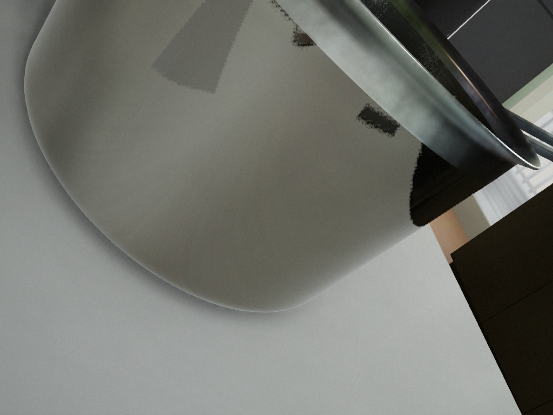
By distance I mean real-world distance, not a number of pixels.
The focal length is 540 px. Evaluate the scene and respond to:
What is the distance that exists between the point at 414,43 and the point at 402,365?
0.514 feet

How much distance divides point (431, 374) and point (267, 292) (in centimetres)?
13.6

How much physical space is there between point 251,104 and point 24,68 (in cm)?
11.4

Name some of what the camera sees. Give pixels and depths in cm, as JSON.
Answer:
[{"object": "silver pot", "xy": [209, 129], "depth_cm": 14.0}]

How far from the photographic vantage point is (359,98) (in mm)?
128

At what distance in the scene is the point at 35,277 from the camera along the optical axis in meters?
0.147

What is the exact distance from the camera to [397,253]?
1.137 ft

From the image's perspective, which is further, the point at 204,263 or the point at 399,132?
the point at 204,263

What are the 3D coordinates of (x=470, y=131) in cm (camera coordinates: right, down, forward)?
(4.9, -1.9, 13.6)

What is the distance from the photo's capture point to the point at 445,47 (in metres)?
0.256

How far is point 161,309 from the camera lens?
17.2 centimetres

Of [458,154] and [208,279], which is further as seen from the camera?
[208,279]

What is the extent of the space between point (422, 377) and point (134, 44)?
208 mm

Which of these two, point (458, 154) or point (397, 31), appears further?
point (397, 31)

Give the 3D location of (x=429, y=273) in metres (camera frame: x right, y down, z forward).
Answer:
(0.103, 0.044, 0.363)

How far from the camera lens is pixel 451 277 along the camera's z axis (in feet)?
1.281

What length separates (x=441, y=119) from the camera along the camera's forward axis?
0.132m

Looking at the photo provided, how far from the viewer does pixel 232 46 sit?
0.129 m
